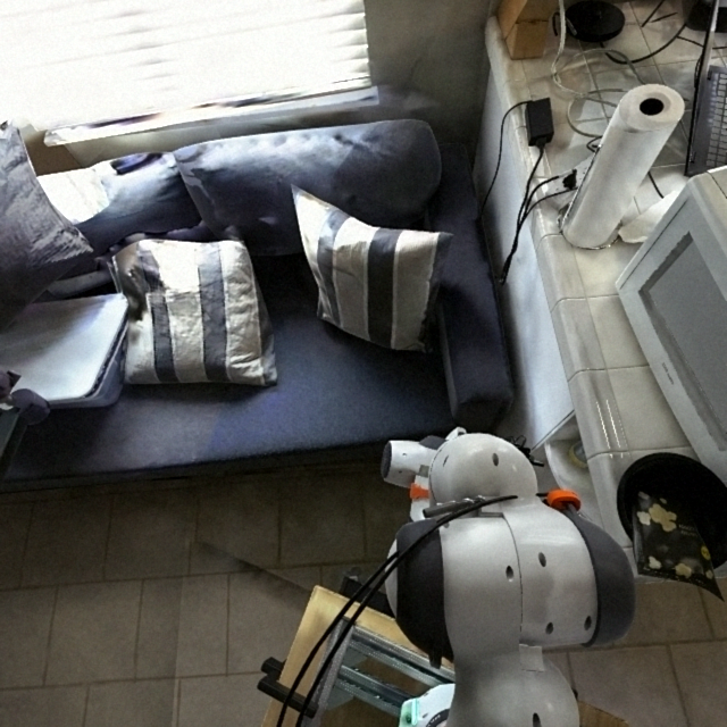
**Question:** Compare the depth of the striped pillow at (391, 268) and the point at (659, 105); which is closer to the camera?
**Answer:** The point at (659, 105).

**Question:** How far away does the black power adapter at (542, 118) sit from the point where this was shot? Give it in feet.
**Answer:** About 3.7 ft.

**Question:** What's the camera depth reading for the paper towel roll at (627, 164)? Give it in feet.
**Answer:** About 2.7 ft.

